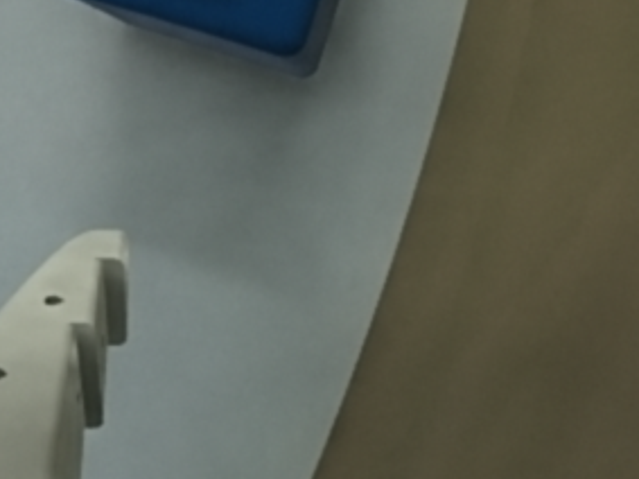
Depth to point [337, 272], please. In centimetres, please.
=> 15.0 cm or so.
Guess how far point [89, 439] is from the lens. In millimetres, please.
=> The depth is 158 mm.
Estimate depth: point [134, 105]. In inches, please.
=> About 5.8 in.
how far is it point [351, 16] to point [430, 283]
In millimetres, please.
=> About 55 mm, straight-line.
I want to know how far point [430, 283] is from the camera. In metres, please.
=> About 0.152 m from the camera.
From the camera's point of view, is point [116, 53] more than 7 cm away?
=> Yes.
